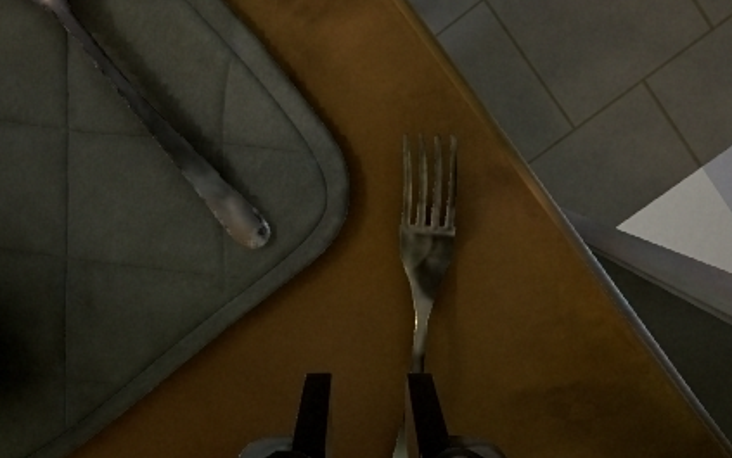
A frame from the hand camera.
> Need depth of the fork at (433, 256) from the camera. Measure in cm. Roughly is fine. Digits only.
22
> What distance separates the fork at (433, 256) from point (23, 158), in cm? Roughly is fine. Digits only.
16
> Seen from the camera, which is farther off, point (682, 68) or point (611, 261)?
point (682, 68)
